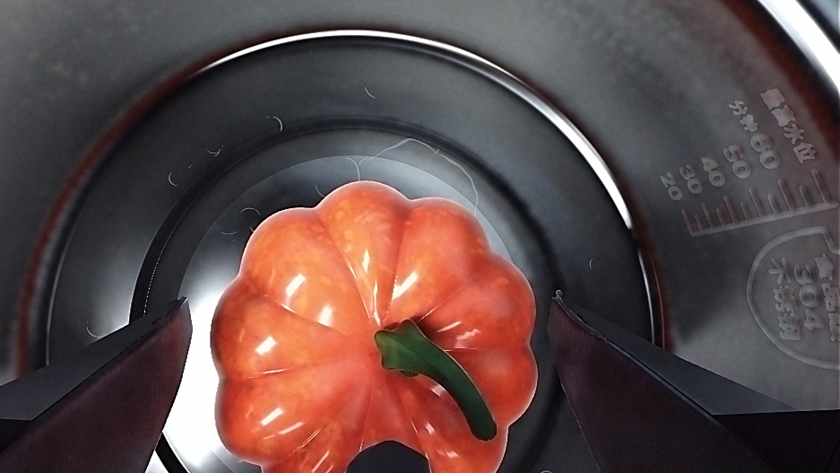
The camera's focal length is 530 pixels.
So is point [558, 214] left of the fingers, or right of them?
=> Easy: right.
Vertical misalignment, gripper frame, to point [558, 214]: how much and which way (centimetres)?
=> It's 1.0 centimeters up.
How far past the fingertips, in the pointing direction, is point [558, 214] (centimetres)?
=> About 4.2 centimeters along the axis.
